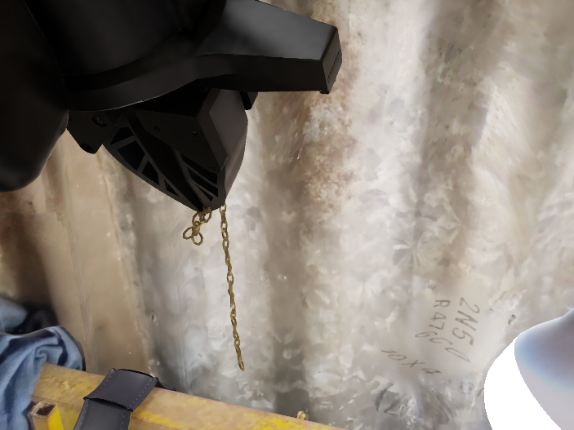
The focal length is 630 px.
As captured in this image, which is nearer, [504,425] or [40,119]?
[40,119]

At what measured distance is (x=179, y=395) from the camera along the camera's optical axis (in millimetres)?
378

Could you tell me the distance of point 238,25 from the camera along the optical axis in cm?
19.3

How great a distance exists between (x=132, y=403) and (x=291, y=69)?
0.249 metres

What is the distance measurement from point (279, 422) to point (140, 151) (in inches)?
7.02

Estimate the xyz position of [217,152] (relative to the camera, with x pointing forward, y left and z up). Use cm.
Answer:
(22.7, 2.5, 2.2)

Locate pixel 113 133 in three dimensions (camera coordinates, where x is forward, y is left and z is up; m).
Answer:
(0.251, 0.069, 0.032)

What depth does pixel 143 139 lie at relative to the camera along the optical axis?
9.81 inches

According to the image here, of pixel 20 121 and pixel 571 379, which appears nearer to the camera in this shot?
pixel 20 121

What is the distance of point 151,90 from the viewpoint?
0.192m

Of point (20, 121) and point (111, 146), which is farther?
point (111, 146)

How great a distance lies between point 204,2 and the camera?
7.52 inches

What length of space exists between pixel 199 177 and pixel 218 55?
0.278ft

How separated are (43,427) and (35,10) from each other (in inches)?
10.89

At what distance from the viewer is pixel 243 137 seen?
259 mm

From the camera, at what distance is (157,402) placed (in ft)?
1.222

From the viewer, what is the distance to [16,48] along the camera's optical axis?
157 millimetres
